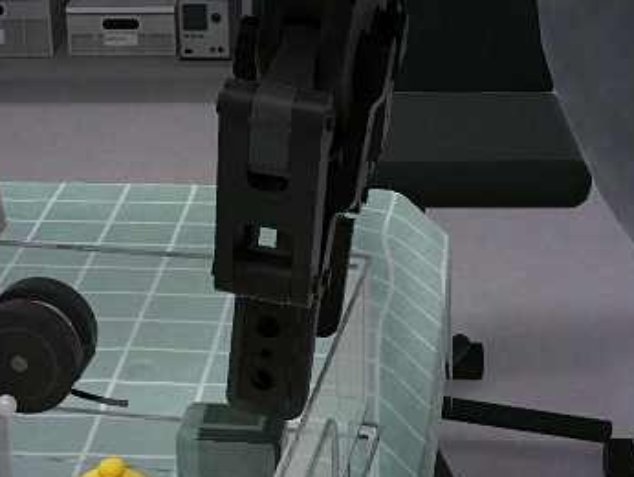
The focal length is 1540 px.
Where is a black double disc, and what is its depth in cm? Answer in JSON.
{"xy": [10, 340], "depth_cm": 49.7}
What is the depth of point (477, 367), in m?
2.376
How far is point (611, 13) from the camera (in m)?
0.148
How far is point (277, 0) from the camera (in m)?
0.365
